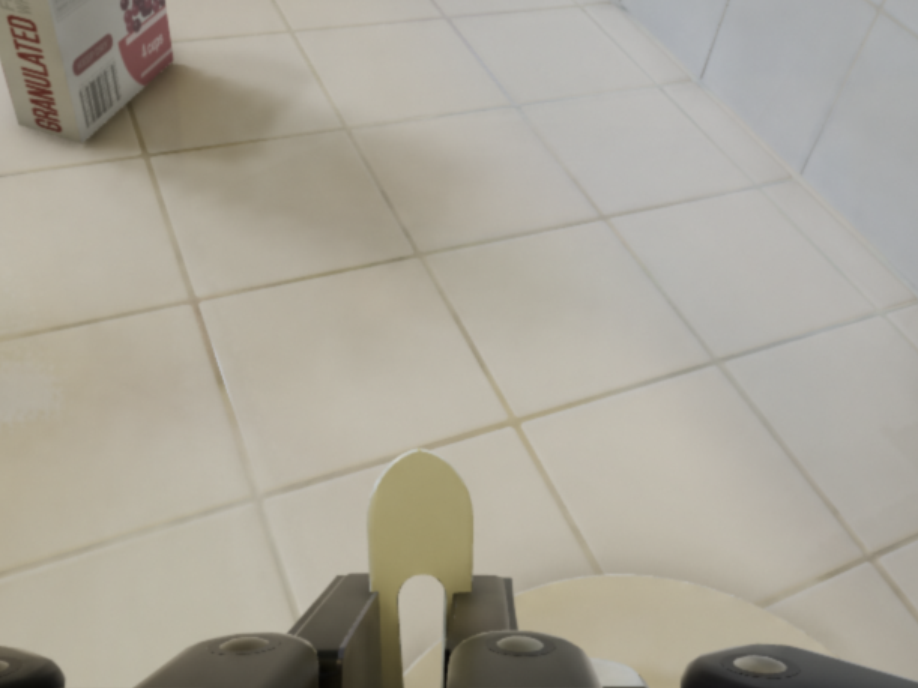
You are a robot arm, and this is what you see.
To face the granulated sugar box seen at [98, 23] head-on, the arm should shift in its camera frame up.
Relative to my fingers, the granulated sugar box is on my left.
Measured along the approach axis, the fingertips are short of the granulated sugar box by 317 millimeters.
